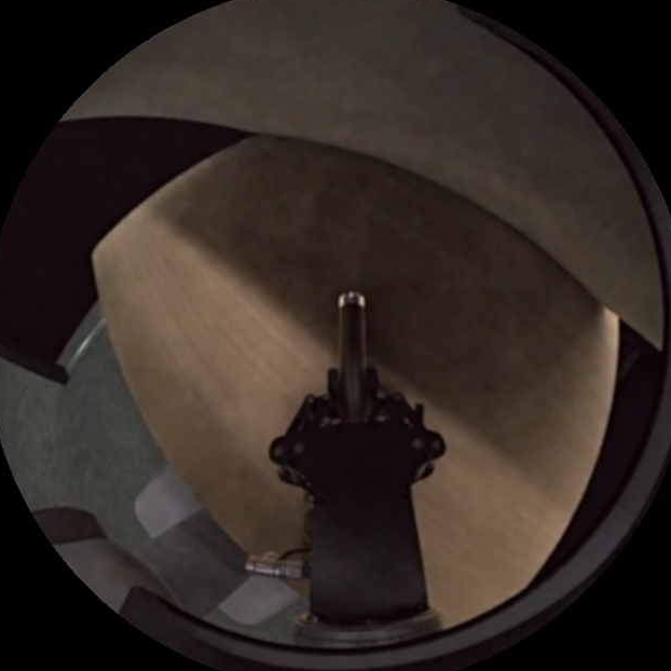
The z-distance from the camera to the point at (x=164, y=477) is seventeen inches.
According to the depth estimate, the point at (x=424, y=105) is three inches from the camera.
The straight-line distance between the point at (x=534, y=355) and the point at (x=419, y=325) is five inches.
